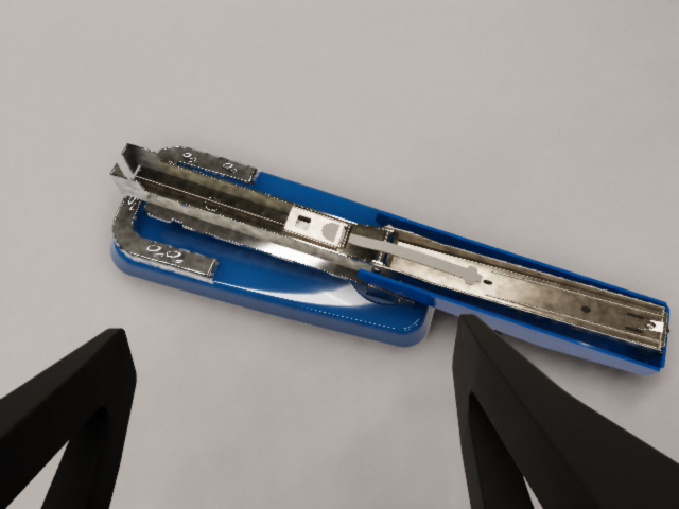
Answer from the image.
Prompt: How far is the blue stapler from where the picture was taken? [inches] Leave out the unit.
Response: 9.0

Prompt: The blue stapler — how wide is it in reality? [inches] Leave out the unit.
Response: 2.0

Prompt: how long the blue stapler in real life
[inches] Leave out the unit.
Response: 8.4

